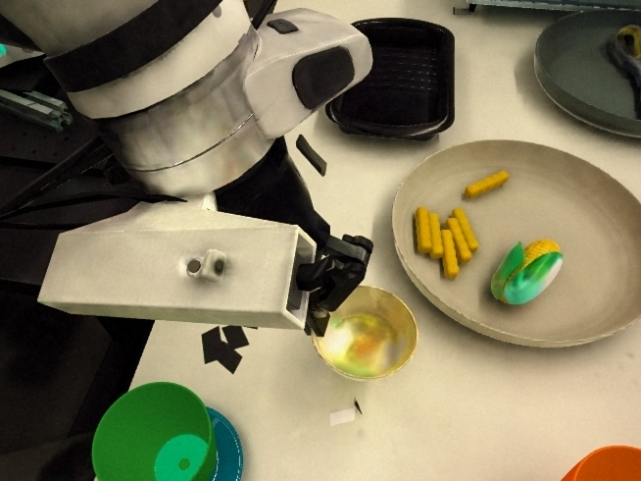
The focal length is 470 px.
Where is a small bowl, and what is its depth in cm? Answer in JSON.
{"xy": [388, 330], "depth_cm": 39.1}
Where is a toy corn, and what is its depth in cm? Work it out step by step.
Position in the image: (546, 256)
Endpoints: (505, 303), (548, 239)
Size in pixels = √((548 - 505)² + (303 - 239)²) = 77 px
Real size ≈ 7.4 cm
Distance from the camera = focal length × real size / size in pixels = 470 × 7.4 / 77 = 45.2 cm
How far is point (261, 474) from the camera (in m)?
0.369
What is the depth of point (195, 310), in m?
0.180
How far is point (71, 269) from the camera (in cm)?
21.9
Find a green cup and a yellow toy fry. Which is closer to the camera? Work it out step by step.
Green cup: at (153, 464), depth ≈ 36.7 cm
Yellow toy fry: at (501, 179), depth ≈ 51.4 cm
Depths: 36.7 < 51.4
Answer: green cup
